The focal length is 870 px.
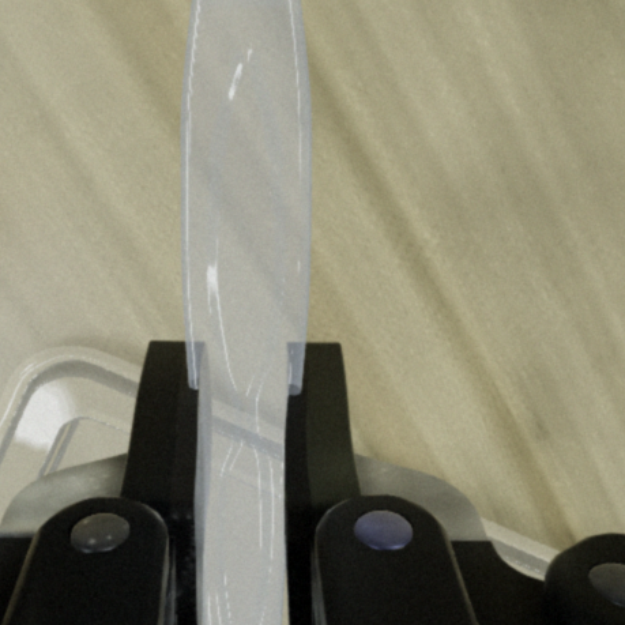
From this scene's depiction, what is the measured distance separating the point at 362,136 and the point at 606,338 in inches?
2.79

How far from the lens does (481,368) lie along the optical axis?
200 mm

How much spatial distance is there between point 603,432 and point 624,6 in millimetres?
95

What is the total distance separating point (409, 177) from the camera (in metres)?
0.180

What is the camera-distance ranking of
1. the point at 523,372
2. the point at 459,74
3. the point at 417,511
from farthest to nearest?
the point at 523,372 → the point at 459,74 → the point at 417,511

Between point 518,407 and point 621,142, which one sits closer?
point 621,142

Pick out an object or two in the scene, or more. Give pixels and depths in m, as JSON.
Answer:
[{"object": "plastic cutlery", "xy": [243, 587], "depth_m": 0.113}]

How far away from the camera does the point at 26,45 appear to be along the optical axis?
0.166m

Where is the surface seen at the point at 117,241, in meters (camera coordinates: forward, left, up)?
(0.184, 0.042, 0.015)

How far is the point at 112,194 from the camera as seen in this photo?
0.180 meters

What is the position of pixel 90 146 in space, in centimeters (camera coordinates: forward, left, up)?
(17.5, 4.6, 3.4)

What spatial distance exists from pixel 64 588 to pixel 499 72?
136 millimetres

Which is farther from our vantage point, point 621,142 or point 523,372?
point 523,372

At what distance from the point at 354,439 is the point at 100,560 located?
0.449 feet

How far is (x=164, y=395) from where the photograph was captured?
102 mm

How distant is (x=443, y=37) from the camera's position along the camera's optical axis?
169 mm

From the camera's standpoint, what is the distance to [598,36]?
17.0 cm

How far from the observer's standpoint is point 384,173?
0.180 m
